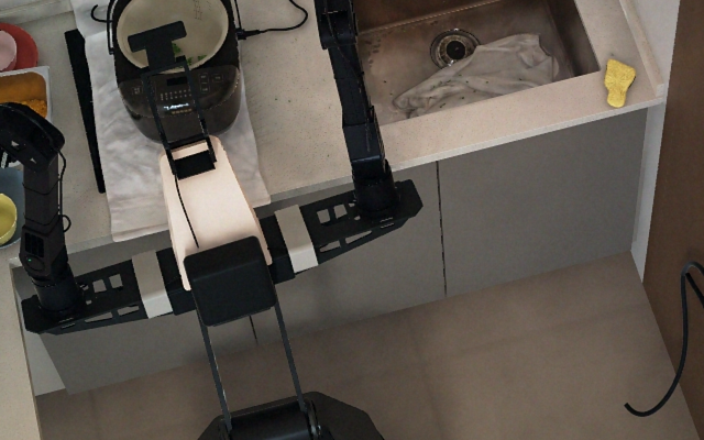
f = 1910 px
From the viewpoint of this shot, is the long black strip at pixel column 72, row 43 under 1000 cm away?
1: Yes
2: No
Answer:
1
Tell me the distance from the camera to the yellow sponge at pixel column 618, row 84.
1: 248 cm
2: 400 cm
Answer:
2
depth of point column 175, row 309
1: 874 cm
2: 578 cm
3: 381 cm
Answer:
3
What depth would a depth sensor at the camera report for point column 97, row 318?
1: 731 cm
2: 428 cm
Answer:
2
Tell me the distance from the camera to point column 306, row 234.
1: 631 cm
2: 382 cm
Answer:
2
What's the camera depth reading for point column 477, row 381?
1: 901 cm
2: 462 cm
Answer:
2
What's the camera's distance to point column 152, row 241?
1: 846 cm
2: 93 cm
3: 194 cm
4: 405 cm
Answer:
4
